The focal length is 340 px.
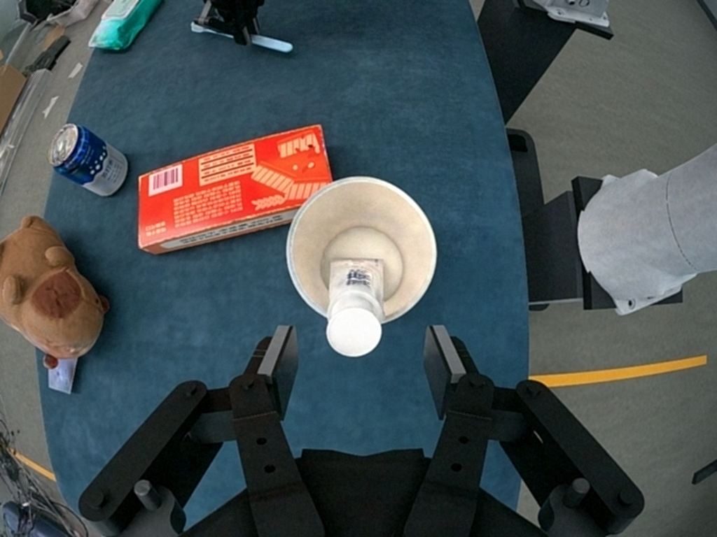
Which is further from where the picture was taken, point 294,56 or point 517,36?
point 517,36

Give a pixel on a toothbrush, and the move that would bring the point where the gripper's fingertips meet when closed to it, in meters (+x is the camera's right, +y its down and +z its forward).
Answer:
(278, 44), offset (-0.108, -0.334, 0.233)

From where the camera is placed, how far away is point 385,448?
1.103 ft

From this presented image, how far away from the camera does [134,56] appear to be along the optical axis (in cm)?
40.9

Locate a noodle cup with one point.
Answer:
(392, 235)

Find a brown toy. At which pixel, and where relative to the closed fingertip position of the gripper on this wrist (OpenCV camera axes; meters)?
(69,308), offset (-0.314, 0.009, 0.129)

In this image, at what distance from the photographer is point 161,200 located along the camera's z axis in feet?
1.043

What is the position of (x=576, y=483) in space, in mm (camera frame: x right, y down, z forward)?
(52, 52, 58)

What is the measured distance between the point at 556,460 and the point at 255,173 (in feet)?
1.086

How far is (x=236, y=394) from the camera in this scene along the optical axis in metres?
0.094

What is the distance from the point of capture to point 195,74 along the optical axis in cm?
39.9

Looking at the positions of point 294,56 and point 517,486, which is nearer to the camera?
point 517,486

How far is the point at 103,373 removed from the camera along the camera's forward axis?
13.55 inches

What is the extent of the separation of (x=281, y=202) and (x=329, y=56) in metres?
0.243

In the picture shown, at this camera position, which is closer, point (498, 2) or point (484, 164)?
point (484, 164)

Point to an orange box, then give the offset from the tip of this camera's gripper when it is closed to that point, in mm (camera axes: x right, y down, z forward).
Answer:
(168, 214), offset (-202, -91, 174)

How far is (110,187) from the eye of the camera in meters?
0.354

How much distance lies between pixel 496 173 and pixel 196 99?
409 millimetres

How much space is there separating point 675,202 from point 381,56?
39.3 centimetres

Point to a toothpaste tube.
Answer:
(342, 284)

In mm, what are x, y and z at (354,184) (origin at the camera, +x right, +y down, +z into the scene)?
(-3, -66, 261)

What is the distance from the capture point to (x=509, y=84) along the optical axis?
65.3cm
